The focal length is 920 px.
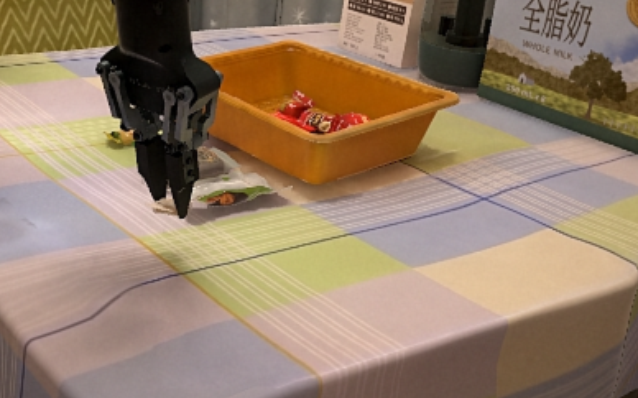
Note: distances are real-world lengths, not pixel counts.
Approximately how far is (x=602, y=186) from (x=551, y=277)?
0.757 ft

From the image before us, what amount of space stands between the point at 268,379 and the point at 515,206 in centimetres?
38.3

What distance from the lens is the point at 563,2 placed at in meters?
1.072

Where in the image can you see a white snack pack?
[234,193]

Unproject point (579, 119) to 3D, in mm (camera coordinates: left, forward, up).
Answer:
(-294, 1080, 90)

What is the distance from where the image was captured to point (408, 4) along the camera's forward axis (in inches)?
49.10

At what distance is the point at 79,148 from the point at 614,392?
1.769 ft

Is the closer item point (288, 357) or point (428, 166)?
point (288, 357)

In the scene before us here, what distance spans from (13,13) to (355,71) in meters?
0.999

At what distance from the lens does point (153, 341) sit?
0.589 m

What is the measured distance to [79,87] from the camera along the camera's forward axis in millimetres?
1066

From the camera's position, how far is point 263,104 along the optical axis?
1.061m

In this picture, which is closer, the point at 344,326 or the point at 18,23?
the point at 344,326

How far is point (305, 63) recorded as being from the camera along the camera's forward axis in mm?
1067

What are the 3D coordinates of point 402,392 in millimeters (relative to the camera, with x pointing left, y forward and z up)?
(-55, 617, -129)

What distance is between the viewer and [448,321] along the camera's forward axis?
0.646m

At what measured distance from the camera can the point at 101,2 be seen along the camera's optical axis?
1846 millimetres

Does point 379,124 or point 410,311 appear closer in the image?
point 410,311
